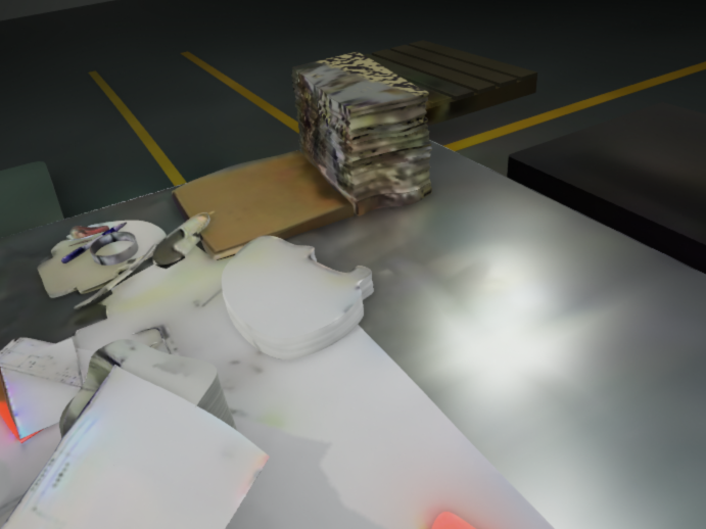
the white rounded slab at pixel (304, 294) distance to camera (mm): 876
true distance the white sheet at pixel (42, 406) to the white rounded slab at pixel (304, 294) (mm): 378
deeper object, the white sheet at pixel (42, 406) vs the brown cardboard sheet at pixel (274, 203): brown cardboard sheet
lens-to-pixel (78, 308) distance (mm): 938
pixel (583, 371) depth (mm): 771
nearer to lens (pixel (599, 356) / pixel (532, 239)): pixel (599, 356)
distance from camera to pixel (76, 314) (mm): 935
